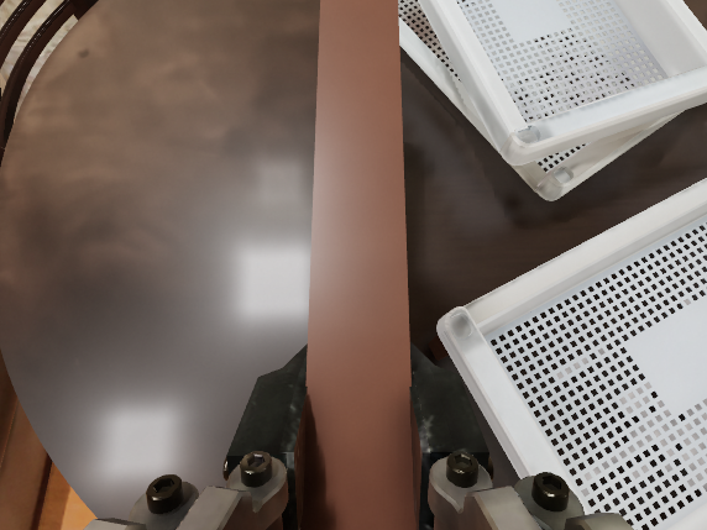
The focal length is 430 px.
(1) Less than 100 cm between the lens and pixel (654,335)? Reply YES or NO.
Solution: YES
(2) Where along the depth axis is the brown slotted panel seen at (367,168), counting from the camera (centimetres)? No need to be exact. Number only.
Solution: 12
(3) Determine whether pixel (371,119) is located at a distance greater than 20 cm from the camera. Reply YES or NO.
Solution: NO
